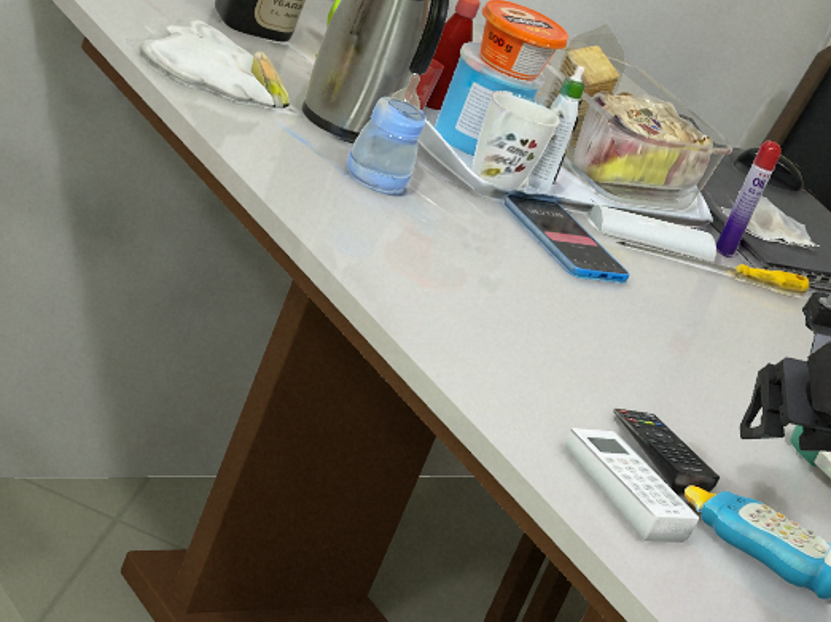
For this image, determine the depth of the black remote at pixel (701, 474).
1) 210 cm 2) 445 cm
1)
Distance of the white cloth at pixel (228, 77) relative to the black remote at pixel (701, 474)?
1) 81 cm 2) 157 cm 3) 21 cm 4) 41 cm
1)
Before I do anything, I need to know how wide the blue baby bottle at pixel (371, 147) is.
1) 12 cm 2) 7 cm
2)
which of the white cloth at pixel (228, 77) and the blue toy phone at pixel (796, 544) does the camera see from farther away
1) the blue toy phone 2) the white cloth
2)
